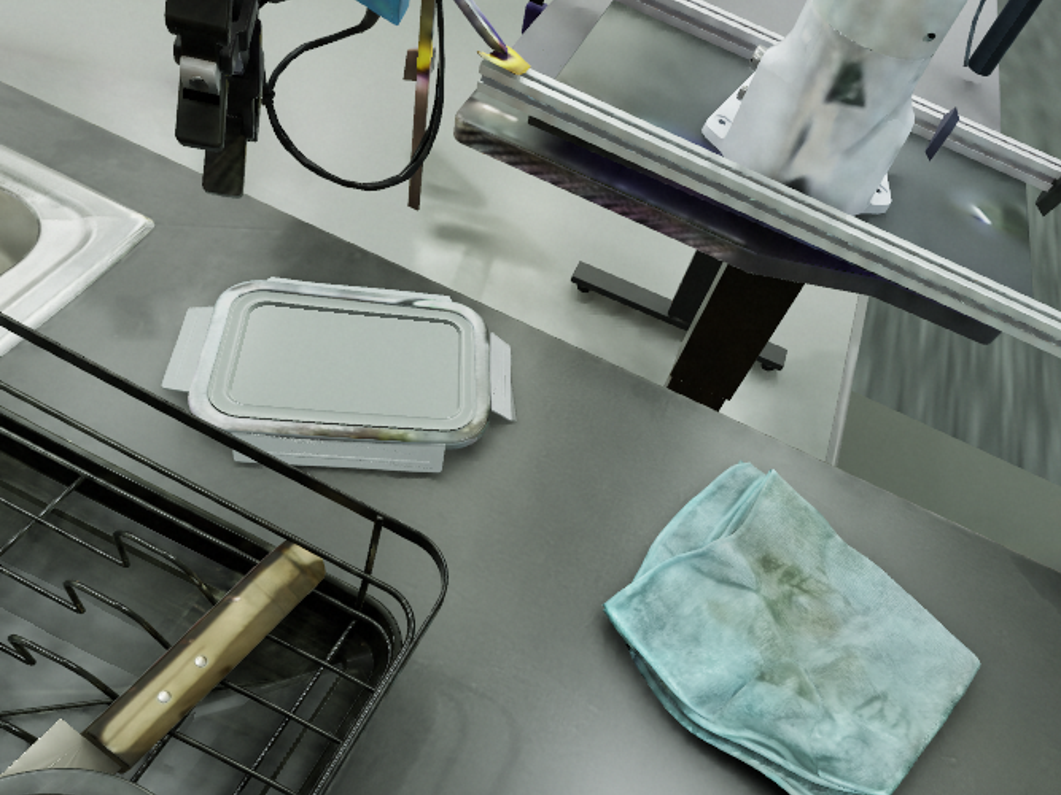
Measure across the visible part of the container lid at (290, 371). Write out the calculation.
Physical span ≈ 21.3 cm
Opposite edges: (170, 359), (511, 395)
Apparent span = √((511 − 170)² + (395 − 359)²) = 343 px
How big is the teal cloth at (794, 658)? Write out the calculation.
Physical span ≈ 20.0 cm
Opposite edges: (659, 534), (911, 766)
Apparent span = √((911 − 659)² + (766 − 534)²) = 343 px
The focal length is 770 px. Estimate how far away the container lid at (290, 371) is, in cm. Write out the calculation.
Distance from the camera = focal length × physical span / apparent span = 770 × 21.3 / 343 = 47.8 cm
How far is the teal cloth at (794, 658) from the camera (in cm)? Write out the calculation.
Distance from the camera = focal length × physical span / apparent span = 770 × 20.0 / 343 = 44.9 cm
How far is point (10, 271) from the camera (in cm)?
49.1
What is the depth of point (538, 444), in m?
0.528
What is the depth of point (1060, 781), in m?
0.491
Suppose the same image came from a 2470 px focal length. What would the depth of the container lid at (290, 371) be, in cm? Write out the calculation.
Distance from the camera = focal length × physical span / apparent span = 2470 × 21.3 / 343 = 153.4 cm
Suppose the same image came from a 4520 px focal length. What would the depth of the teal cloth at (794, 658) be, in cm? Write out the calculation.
Distance from the camera = focal length × physical span / apparent span = 4520 × 20.0 / 343 = 263.6 cm
